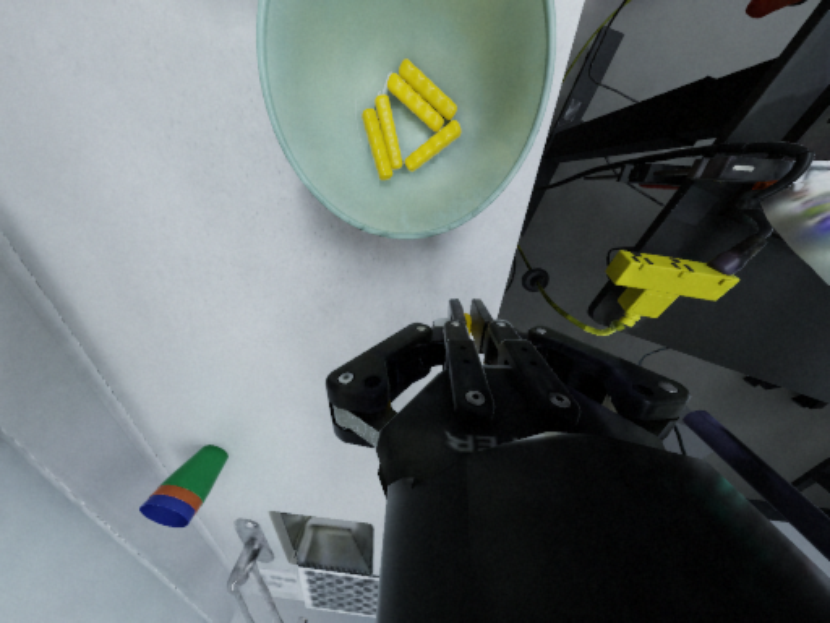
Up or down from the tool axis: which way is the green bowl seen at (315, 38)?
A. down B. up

B.

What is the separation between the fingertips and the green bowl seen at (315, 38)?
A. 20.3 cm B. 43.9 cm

A.

